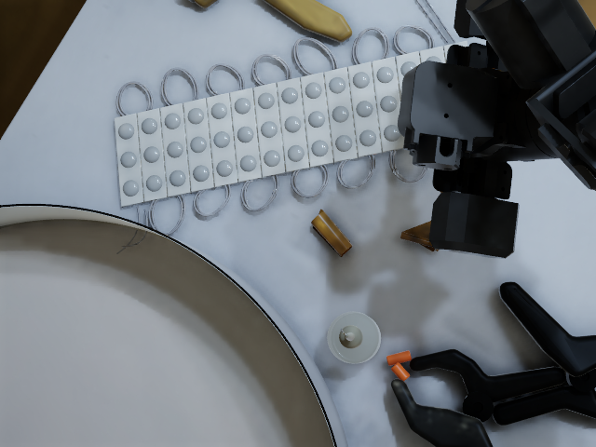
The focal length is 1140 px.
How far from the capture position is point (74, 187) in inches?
38.57

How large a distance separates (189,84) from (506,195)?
311 millimetres

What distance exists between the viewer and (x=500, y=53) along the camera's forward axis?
0.69m

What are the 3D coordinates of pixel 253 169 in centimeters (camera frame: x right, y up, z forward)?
(-3.7, 4.5, 95.9)

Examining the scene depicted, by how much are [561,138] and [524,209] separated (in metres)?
0.28

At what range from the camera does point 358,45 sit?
3.168 ft

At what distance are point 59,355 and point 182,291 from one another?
0.385 ft

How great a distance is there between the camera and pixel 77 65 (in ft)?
3.25

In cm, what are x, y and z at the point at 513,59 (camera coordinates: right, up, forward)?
(12.8, 9.8, 68.1)

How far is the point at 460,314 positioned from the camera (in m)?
0.93

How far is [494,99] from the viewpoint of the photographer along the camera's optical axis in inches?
29.37

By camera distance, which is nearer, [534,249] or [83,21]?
[534,249]

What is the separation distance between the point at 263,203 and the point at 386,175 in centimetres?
10.5

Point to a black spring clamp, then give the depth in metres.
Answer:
(561,342), 0.889 metres

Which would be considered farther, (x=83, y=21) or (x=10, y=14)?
(x=10, y=14)

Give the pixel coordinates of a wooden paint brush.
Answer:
(316, 11)

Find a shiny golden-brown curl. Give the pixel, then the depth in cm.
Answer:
(321,226), 93.7 cm

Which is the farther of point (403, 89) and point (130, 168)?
point (130, 168)

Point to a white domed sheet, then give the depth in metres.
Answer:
(203,139), 0.965 metres

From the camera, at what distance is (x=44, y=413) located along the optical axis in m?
0.96

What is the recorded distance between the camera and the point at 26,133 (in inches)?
38.99
